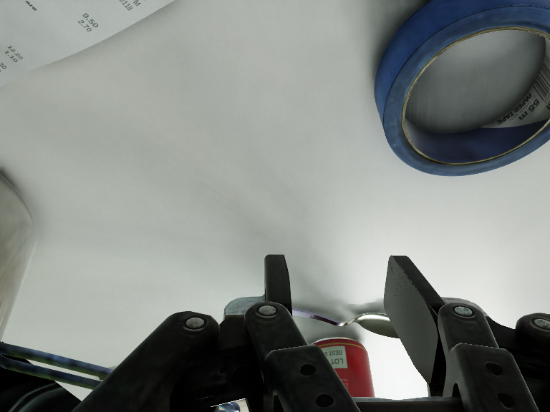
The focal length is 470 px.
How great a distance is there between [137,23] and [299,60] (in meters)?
0.08

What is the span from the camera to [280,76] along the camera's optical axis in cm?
23.7

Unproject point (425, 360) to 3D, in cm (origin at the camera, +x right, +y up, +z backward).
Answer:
(4.2, -4.4, -13.2)

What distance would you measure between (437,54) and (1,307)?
260 millimetres

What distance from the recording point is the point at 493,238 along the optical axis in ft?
1.12

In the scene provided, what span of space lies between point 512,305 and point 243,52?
33.5 centimetres

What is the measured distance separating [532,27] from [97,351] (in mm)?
446

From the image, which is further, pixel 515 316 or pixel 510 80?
pixel 515 316

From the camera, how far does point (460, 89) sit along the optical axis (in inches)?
9.69

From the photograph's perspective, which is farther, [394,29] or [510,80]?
[510,80]

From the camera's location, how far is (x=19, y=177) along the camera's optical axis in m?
0.28

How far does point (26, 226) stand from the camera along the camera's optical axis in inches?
11.39

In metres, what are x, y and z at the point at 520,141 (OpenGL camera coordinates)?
(0.127, 0.034, -0.242)

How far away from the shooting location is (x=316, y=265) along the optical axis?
36.1cm

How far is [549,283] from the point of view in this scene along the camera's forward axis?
0.39 meters

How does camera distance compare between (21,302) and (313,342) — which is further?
(313,342)

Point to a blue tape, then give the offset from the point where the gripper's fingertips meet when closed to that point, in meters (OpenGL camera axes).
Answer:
[438,159], offset (0.065, 0.051, -0.079)

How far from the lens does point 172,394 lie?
0.387 ft
